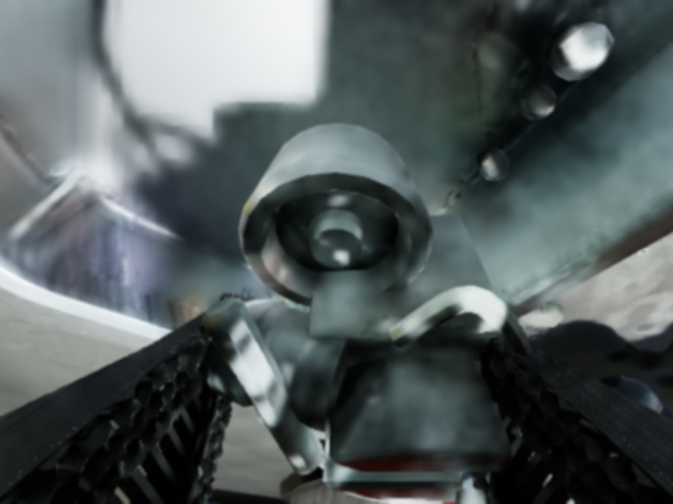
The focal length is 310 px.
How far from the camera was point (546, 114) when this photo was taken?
94 millimetres

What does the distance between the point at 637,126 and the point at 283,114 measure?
0.11 metres

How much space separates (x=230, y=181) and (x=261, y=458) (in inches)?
69.60

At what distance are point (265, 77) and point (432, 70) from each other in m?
0.05

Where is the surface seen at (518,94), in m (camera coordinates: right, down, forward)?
(0.060, -0.052, 0.100)

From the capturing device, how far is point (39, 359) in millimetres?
932

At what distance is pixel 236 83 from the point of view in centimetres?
10.5

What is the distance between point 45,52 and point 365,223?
0.10 metres

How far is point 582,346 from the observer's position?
2.409 ft

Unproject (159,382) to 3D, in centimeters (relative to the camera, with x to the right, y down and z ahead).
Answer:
(-3.1, 2.3, 5.6)

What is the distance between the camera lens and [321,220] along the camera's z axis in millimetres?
70

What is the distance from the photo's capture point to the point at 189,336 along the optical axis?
69 mm

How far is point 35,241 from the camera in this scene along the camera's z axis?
0.398 ft

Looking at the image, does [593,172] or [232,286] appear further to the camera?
[232,286]

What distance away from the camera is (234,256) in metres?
0.16

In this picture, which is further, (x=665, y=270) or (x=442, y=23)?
(x=665, y=270)

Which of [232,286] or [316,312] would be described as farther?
[232,286]
